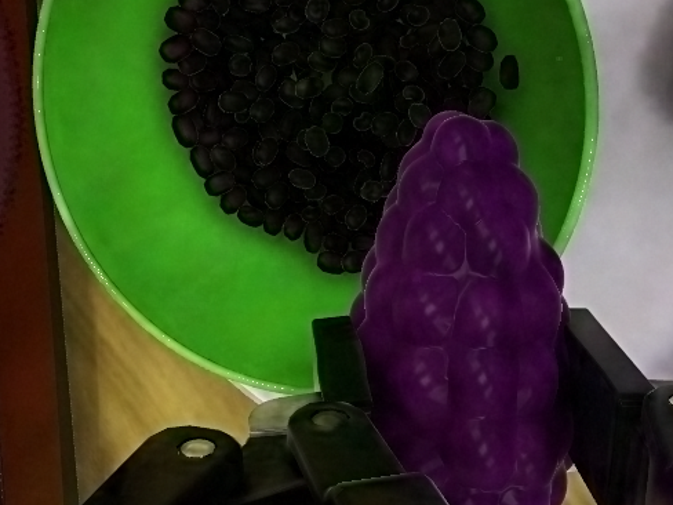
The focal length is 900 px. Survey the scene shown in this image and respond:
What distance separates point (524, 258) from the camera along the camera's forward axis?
14.9 centimetres

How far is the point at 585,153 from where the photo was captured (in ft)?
0.738

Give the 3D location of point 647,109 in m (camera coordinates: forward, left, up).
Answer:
(0.288, -0.096, 0.044)

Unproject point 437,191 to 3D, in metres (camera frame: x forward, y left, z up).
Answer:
(0.150, -0.017, 0.010)

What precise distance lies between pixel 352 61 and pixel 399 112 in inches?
0.87

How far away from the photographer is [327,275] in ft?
1.004

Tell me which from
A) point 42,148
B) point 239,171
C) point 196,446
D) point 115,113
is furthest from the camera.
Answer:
point 239,171

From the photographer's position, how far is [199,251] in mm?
301

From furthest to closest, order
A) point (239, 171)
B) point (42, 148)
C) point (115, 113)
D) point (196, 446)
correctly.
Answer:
point (239, 171) > point (115, 113) > point (42, 148) > point (196, 446)

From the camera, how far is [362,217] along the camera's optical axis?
0.986 ft

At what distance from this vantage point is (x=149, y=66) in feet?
0.965

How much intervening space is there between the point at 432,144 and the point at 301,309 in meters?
0.149

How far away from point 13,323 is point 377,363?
0.193 meters

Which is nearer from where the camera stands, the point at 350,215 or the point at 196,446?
the point at 196,446

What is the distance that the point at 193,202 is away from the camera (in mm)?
308

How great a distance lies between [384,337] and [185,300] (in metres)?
0.145

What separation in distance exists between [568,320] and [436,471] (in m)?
0.037

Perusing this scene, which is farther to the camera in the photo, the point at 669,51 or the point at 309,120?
the point at 309,120

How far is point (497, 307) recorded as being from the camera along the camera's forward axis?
14.6 centimetres

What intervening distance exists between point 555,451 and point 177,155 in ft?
0.633

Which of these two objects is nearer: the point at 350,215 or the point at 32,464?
the point at 350,215

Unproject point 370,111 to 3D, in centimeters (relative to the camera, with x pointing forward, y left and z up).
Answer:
(29.8, -1.1, 4.6)

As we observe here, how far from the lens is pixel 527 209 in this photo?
0.493 ft
